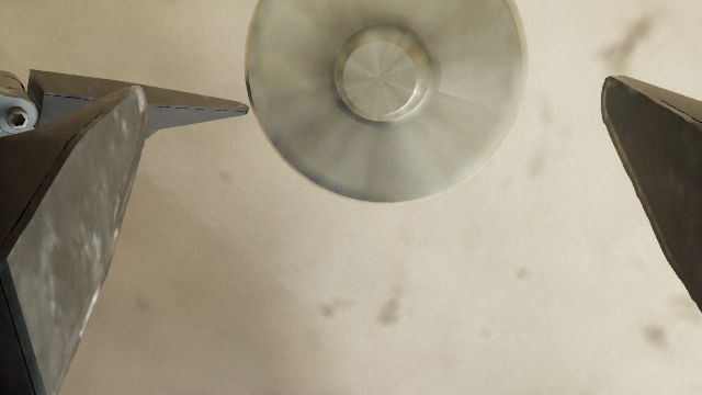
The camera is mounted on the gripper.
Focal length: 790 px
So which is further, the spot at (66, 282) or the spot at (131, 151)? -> the spot at (131, 151)
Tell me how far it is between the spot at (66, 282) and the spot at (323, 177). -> 0.080 m
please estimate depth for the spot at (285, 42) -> 0.157 m
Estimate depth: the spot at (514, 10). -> 0.153 m
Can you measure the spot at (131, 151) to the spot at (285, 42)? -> 0.048 m
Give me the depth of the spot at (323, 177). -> 0.165 m
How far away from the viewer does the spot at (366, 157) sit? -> 0.162 m
